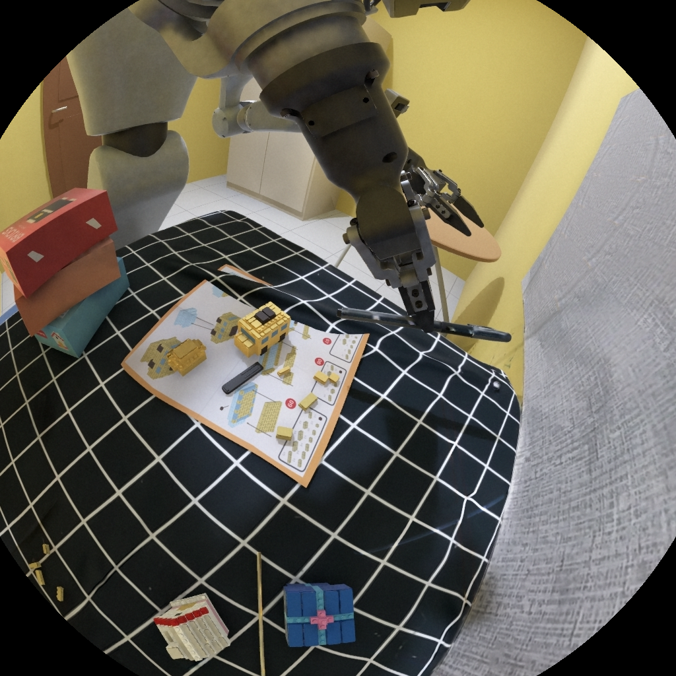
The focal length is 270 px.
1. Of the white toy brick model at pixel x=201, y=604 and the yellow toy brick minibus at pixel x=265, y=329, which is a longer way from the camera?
yellow toy brick minibus
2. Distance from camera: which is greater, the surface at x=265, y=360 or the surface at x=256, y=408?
surface at x=265, y=360
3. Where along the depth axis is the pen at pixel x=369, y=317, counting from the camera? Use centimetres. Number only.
21.1
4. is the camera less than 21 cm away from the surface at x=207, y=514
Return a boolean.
True
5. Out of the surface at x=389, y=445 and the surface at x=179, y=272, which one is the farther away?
surface at x=179, y=272
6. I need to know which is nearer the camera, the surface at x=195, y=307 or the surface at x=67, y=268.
surface at x=67, y=268
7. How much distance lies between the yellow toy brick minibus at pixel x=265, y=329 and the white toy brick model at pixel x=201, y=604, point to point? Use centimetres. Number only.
21.0
